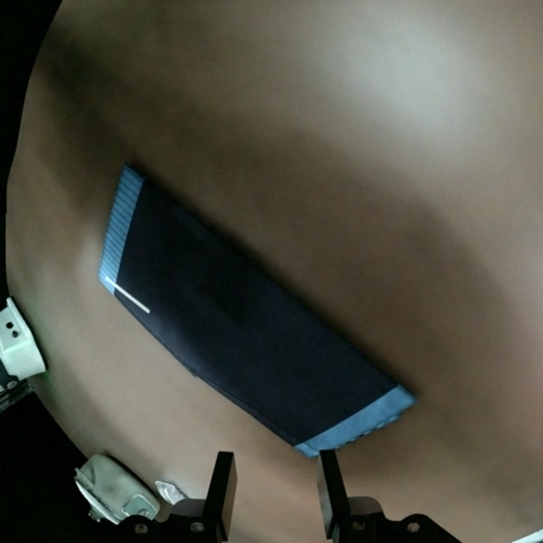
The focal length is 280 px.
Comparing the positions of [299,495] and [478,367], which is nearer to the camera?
[478,367]

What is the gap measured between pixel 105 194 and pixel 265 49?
0.682 feet

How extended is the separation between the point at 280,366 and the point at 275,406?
49mm

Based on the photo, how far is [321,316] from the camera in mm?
195

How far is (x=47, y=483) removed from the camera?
0.652 metres

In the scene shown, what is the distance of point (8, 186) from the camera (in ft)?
1.231

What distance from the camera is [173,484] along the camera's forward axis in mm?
443

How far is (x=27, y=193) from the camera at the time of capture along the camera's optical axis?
329 mm

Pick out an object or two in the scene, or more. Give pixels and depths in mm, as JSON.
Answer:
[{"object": "off-white pot", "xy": [119, 498], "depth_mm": 462}, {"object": "shorts", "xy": [164, 269], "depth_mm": 228}]

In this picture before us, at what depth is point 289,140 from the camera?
16.4 cm

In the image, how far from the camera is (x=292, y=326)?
0.196 meters

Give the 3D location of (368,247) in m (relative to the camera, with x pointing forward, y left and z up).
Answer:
(0.167, -0.061, 0.015)

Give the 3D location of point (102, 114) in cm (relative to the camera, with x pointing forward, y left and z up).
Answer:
(21.8, 17.5, 16.2)

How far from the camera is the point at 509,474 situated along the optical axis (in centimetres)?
16.3

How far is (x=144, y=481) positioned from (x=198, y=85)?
0.860 metres

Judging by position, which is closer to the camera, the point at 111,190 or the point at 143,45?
the point at 143,45

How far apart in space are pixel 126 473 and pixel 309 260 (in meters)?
0.761

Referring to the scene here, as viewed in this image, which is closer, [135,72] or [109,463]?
[135,72]
